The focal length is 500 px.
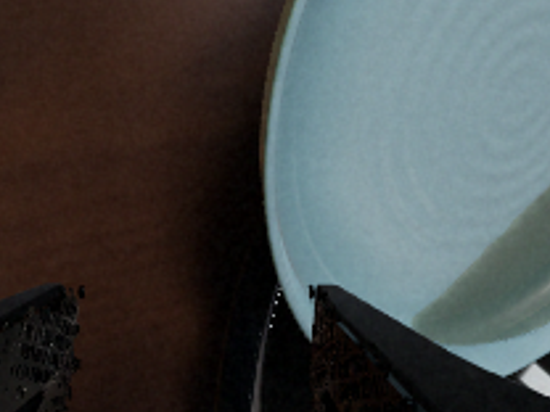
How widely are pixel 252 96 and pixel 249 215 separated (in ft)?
0.121

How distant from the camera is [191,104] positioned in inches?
5.56

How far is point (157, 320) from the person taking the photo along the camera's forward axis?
15.6cm

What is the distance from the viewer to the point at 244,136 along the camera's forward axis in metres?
0.149

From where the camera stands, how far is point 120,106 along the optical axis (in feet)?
0.442

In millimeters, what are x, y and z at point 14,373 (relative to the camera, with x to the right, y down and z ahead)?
(-30, 19, 58)

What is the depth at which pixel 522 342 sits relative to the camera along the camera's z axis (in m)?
0.188

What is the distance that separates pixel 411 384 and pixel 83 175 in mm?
117

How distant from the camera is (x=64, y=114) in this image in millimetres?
130

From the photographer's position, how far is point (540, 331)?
19.1cm

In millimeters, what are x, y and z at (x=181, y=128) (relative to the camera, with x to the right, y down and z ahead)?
(-29, -24, 142)

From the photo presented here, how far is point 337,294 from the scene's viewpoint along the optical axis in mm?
72

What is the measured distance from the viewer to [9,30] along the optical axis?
12.0 cm

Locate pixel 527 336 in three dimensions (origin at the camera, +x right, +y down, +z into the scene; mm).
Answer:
(86, 43, 189)
